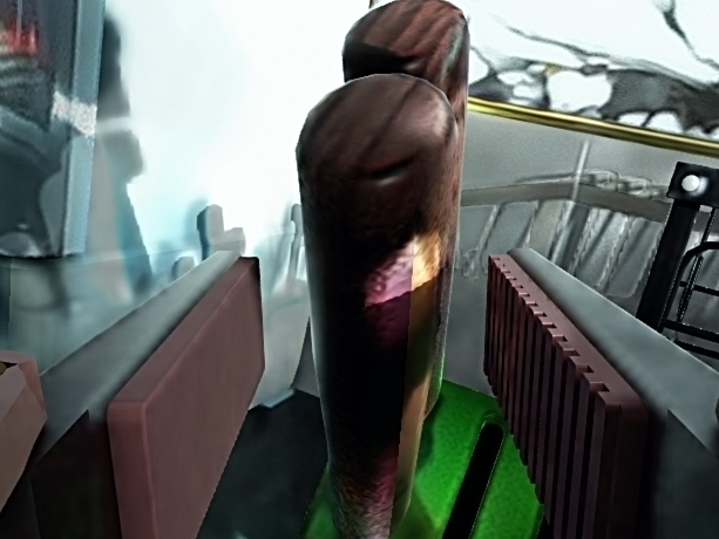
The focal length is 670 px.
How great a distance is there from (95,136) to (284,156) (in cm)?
19.3

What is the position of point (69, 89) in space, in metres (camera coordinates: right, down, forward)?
(-0.141, -0.087, 0.333)

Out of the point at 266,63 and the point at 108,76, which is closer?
the point at 108,76

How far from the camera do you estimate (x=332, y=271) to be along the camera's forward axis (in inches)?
3.76

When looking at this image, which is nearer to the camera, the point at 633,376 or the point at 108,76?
the point at 633,376

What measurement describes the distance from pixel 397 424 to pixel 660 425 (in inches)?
3.02

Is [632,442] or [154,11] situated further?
[154,11]

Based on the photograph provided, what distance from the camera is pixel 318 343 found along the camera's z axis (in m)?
0.11

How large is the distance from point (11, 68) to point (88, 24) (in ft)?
0.14

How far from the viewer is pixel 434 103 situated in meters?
0.10

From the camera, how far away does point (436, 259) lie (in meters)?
0.10

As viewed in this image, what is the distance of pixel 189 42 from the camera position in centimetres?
40.5

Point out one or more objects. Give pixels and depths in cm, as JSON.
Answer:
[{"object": "small knife", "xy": [363, 363], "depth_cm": 10.7}]

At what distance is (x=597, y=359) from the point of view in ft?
0.20

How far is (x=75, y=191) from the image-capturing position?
351 mm

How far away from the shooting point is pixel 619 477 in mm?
52

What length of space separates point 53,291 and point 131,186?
0.07 meters

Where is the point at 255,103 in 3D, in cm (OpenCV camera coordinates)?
(-7.4, -11.6, 48.0)
